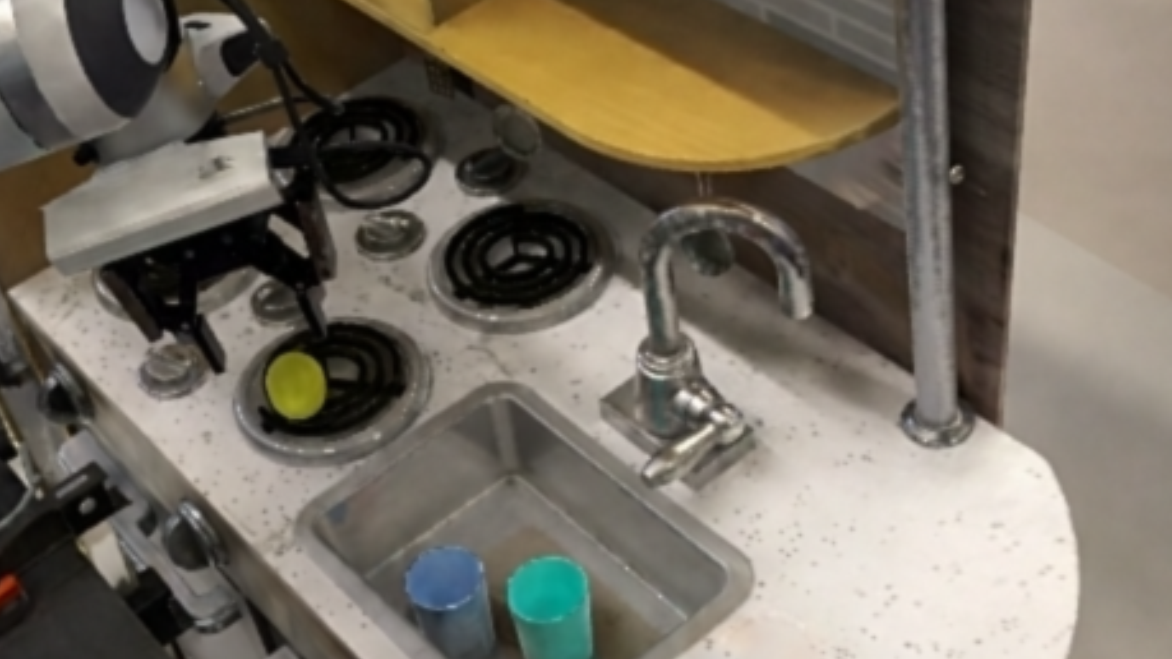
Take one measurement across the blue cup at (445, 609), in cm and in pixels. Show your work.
Real size: about 4.6 cm
Endpoints: (416, 619), (487, 595)
Size in pixels = sqrt((487 - 416)^2 + (619 - 595)^2) = 75 px
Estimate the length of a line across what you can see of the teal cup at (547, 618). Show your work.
Real size: about 4.5 cm
Endpoints: (513, 621), (589, 615)
Size in pixels = sqrt((589 - 513)^2 + (621 - 615)^2) = 76 px
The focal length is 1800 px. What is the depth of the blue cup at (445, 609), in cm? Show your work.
Depth = focal length * real size / size in pixels = 1800 * 4.6 / 75 = 110.4 cm
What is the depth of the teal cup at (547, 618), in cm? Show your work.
Depth = focal length * real size / size in pixels = 1800 * 4.5 / 76 = 106.6 cm
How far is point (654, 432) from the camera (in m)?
1.110
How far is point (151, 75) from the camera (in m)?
0.910
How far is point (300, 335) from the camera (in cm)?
124.0
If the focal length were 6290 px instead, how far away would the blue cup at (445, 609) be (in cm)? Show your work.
Depth = focal length * real size / size in pixels = 6290 * 4.6 / 75 = 385.8 cm
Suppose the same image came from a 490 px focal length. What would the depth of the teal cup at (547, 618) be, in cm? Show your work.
Depth = focal length * real size / size in pixels = 490 * 4.5 / 76 = 29.0 cm
